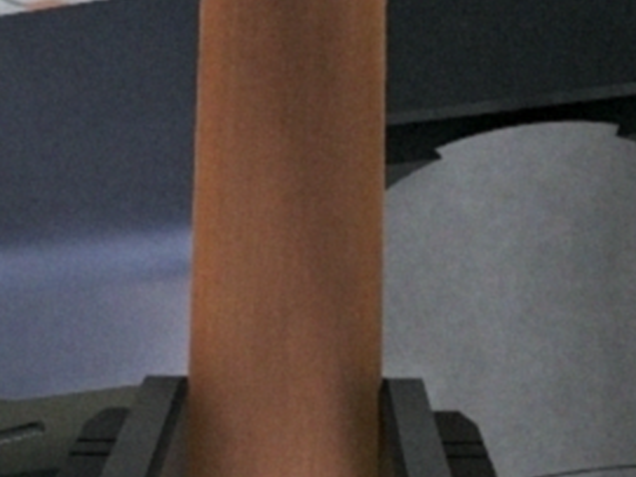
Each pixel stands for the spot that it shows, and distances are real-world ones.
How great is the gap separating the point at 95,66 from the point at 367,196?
0.408 m

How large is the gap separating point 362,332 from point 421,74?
32.3 cm

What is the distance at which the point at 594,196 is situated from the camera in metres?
0.438

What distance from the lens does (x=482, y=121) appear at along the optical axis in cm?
45.6

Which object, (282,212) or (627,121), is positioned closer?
(282,212)

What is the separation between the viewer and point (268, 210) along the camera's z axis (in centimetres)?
14.4

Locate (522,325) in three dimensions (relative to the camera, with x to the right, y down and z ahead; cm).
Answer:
(8.1, 3.4, 42.4)

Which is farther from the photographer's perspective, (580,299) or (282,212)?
(580,299)

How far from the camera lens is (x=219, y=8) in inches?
5.93

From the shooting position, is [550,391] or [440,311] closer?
[550,391]

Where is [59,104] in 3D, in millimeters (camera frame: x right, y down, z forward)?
(-124, -65, 526)

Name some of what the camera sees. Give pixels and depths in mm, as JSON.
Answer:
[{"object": "wooden rod", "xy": [301, 38], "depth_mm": 146}]

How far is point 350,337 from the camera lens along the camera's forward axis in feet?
0.475

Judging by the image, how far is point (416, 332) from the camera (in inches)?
17.93

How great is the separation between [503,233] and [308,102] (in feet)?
0.987

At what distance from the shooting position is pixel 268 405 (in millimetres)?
141

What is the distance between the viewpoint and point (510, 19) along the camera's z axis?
462mm
